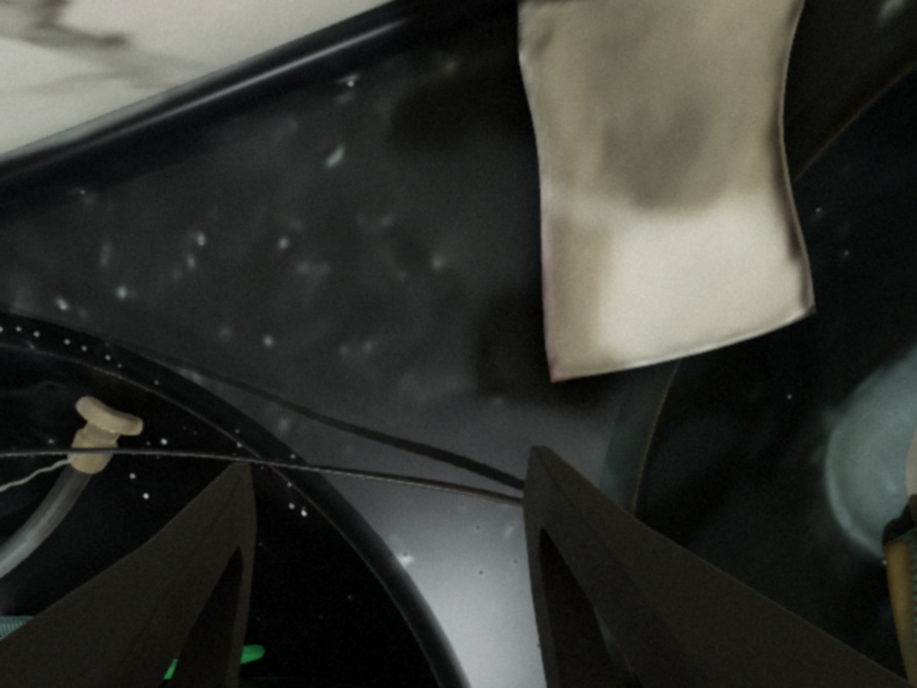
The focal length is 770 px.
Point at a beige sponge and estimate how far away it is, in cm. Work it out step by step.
Pixel: (709, 229)
Endpoints: (540, 182), (789, 178)
Span in the image = √((789 − 540)² + (182 − 178)²) = 249 px
True span ≈ 7.4 cm
Distance = focal length × true span / span in the image = 770 × 7.4 / 249 = 22.9 cm
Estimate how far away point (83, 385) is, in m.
0.454
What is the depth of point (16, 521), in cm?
53.3
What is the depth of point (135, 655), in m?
0.079
